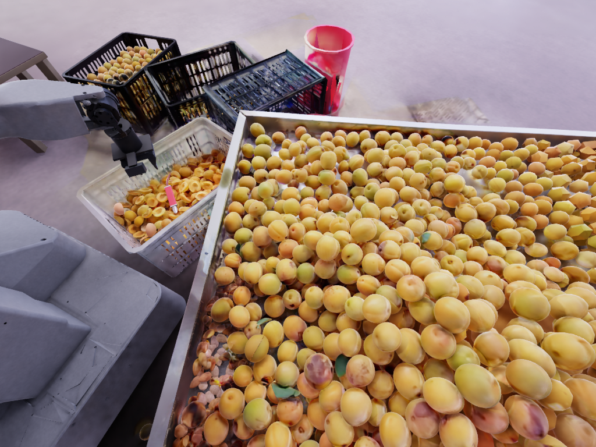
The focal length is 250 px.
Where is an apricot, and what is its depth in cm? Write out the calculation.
Position in the image: (496, 345)
Edges: (478, 356), (506, 340)
Apparent size = √((506 - 478)² + (356 - 340)²) = 32 px
Real size ≈ 4.2 cm
Depth = focal length × real size / apparent size = 250 × 4.2 / 32 = 32.8 cm
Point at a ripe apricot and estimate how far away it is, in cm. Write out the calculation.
Position in the image: (230, 403)
Edges: (219, 399), (243, 407)
Apparent size = √((243 - 219)² + (407 - 399)²) = 25 px
Real size ≈ 4.3 cm
Depth = focal length × real size / apparent size = 250 × 4.3 / 25 = 43.0 cm
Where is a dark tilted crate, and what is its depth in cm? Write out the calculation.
Position in the image: (307, 80)
Edges: (207, 103), (325, 77)
Apparent size = √((325 - 207)² + (103 - 77)²) = 121 px
Real size ≈ 52.6 cm
Depth = focal length × real size / apparent size = 250 × 52.6 / 121 = 108.7 cm
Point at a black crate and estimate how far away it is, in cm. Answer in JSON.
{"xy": [177, 114], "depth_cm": 105.8}
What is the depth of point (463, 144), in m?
0.731
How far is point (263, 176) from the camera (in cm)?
65.9
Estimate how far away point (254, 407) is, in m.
0.391
